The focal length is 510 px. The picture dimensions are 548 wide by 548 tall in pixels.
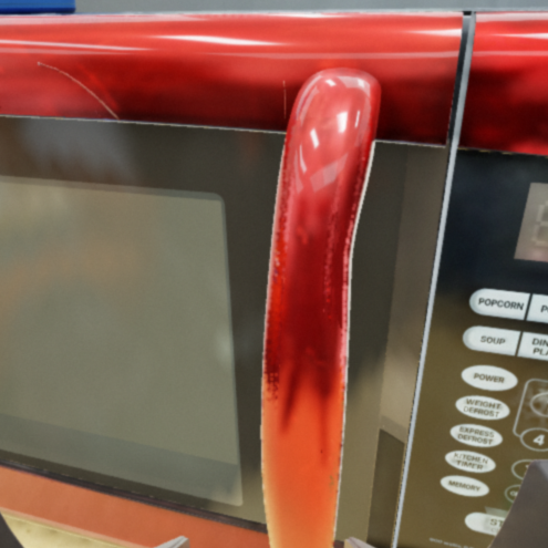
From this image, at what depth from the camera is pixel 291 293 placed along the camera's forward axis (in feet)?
0.440

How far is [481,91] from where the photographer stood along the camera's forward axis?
5.29 inches

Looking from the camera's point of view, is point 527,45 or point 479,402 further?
point 479,402

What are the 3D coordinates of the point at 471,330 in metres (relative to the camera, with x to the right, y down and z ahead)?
(0.065, 0.019, 0.170)

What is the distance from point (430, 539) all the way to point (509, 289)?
0.124m

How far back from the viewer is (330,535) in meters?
0.173

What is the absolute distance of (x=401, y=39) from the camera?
0.446 ft

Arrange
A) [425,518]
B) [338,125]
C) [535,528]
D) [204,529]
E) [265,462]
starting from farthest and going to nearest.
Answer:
[204,529], [425,518], [265,462], [338,125], [535,528]

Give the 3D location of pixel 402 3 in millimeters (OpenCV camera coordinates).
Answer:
(176, -370, 706)

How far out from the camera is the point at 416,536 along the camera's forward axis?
0.720ft

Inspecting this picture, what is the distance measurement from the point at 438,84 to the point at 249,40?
54mm

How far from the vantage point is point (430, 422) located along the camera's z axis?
0.191 m

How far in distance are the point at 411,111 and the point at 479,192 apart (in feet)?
0.103

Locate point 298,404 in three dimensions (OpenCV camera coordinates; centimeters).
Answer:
(0.7, 3.7, 14.5)

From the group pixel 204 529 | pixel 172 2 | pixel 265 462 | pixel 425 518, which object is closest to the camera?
pixel 265 462

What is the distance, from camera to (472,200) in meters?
0.151

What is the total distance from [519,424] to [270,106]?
0.138 meters

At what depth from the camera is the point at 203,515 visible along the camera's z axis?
25.0 centimetres

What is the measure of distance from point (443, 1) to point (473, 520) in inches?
28.00

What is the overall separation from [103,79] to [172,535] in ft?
0.718

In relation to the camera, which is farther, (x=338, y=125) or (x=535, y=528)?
(x=338, y=125)

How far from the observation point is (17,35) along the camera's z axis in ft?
0.546

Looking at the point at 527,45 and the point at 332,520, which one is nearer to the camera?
the point at 527,45
